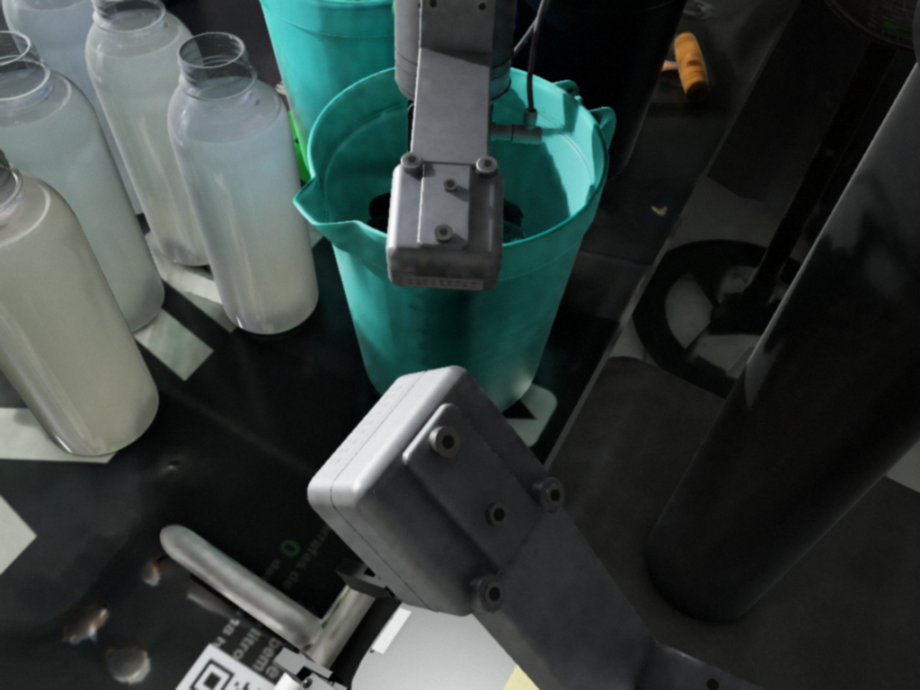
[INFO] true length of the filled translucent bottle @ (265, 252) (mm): 195
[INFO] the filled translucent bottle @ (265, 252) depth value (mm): 469
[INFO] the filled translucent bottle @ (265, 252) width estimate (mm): 67
